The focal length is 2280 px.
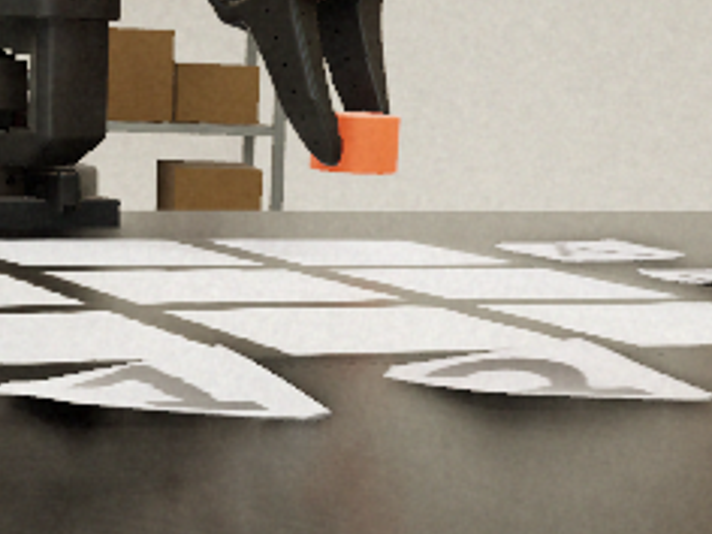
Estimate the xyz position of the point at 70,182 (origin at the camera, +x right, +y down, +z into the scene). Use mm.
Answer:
(-111, -33, 884)

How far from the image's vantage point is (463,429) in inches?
18.05

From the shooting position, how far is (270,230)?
3.001ft

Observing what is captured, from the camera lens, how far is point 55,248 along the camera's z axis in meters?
0.792

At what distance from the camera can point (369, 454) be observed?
427 mm

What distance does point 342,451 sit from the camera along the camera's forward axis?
429mm

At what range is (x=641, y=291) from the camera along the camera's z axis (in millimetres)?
736

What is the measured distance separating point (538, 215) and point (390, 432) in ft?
2.014

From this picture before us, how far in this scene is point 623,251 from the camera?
0.880m

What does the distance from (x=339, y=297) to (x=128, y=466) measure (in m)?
0.275

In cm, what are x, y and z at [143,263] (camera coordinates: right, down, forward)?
(-7.0, -0.1, 74.9)

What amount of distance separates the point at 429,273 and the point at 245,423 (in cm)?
31.5

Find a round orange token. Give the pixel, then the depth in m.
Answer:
[357,134], 0.792 m

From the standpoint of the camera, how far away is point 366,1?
831 mm
